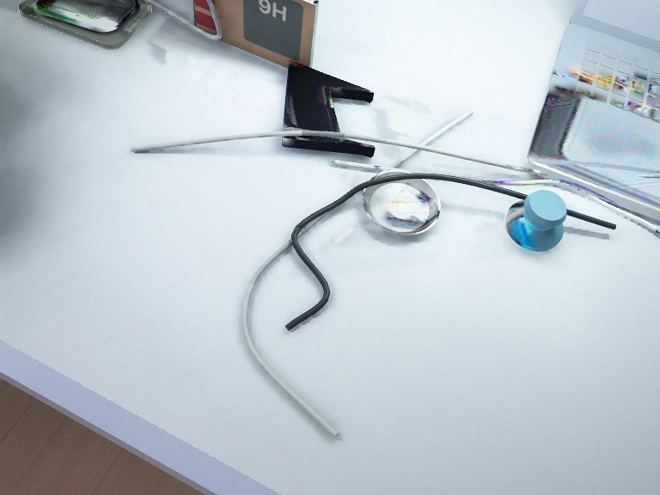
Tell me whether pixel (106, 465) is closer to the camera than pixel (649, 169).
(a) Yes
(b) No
b
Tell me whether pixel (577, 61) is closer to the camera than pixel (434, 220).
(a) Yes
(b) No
b
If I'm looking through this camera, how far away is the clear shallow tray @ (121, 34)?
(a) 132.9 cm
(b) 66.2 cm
b
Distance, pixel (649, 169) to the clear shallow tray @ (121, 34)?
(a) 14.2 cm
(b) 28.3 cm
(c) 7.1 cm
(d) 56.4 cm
d
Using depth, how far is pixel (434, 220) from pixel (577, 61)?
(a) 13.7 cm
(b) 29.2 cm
b
